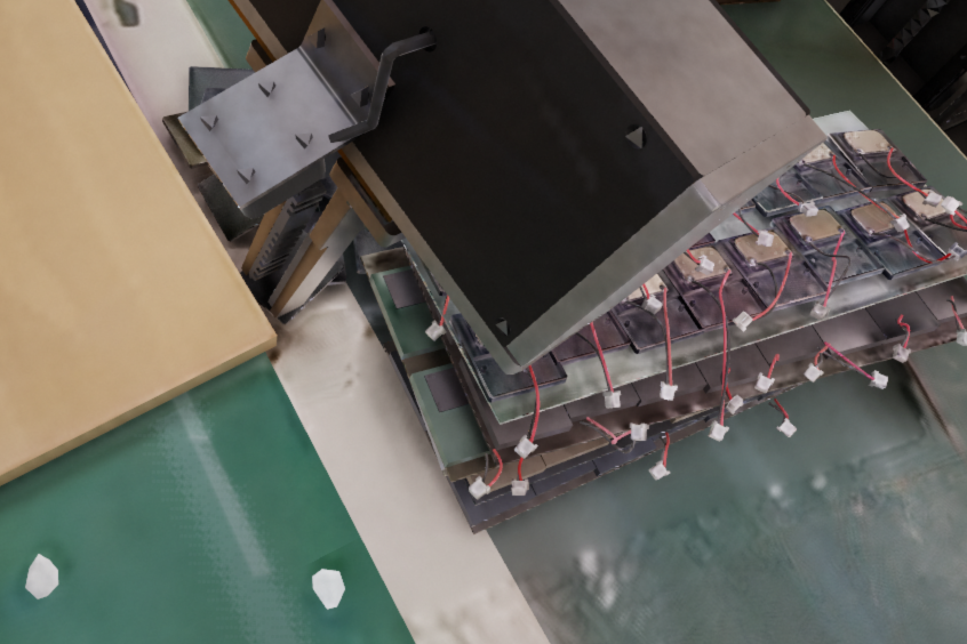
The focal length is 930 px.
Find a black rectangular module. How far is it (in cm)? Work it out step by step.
Pixel: (824, 246)
Edges: (787, 214), (842, 284)
Span in pixels = √((842 - 787)² + (284 - 214)²) = 89 px
Real span ≈ 3.1 cm
Depth = focal length × real span / span in pixels = 930 × 3.1 / 89 = 32.4 cm
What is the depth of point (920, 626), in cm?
32.3
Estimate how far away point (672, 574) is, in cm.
31.6
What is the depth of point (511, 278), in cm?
20.5
